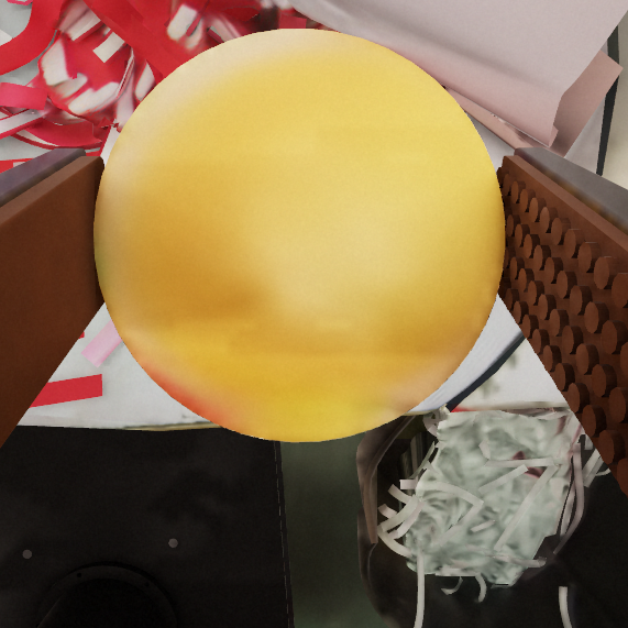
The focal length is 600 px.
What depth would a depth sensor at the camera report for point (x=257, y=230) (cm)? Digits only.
8.5
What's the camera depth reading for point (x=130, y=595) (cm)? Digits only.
78.7
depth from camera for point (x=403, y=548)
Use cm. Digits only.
75.5
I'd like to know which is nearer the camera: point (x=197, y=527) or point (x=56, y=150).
point (x=56, y=150)
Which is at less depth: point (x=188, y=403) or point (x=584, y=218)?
point (x=584, y=218)
